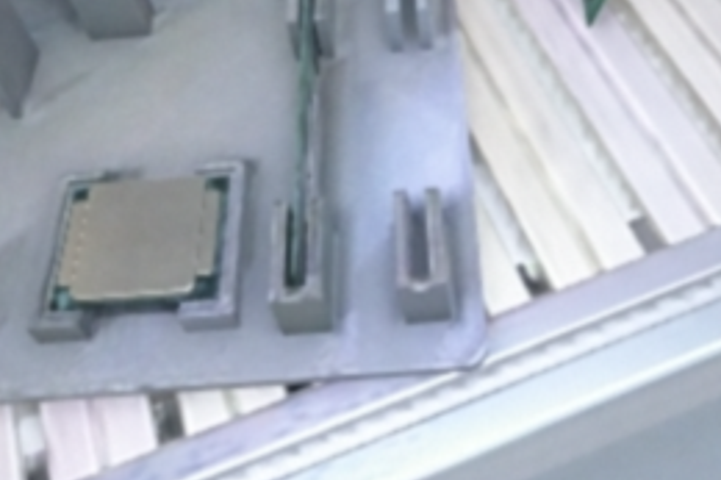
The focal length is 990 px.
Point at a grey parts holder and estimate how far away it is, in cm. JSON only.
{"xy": [106, 51], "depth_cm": 38.0}
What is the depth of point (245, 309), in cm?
30.7
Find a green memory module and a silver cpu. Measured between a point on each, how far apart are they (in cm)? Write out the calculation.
Green memory module: pixel (303, 126), depth ≈ 32.0 cm
Silver cpu: pixel (112, 253), depth ≈ 30.9 cm
Gap in the image plane ≈ 7.1 cm
Depth gap = 32.0 − 30.9 = 1.1 cm
Total distance = √(gap in the image plane² + depth gap²) = √(7.1² + 1.1²) = 7.2 cm
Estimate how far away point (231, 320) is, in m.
0.298
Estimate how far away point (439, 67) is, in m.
0.360
